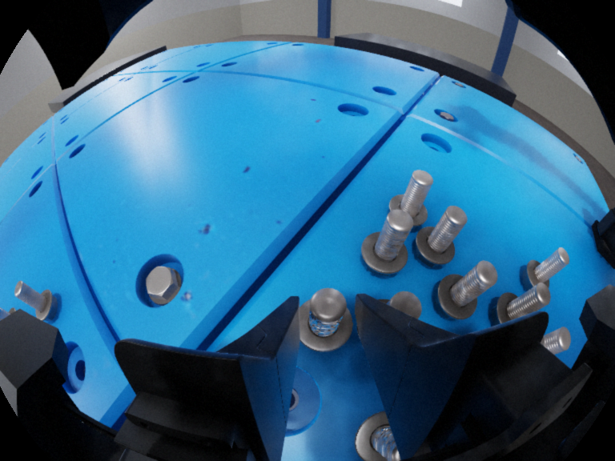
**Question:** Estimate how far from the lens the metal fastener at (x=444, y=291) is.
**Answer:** Its depth is about 13 cm.

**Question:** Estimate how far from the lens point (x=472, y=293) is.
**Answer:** Its depth is about 11 cm.

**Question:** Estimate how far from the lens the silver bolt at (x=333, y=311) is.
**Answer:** Its depth is about 10 cm.

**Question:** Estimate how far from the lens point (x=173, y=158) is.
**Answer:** Its depth is about 24 cm.

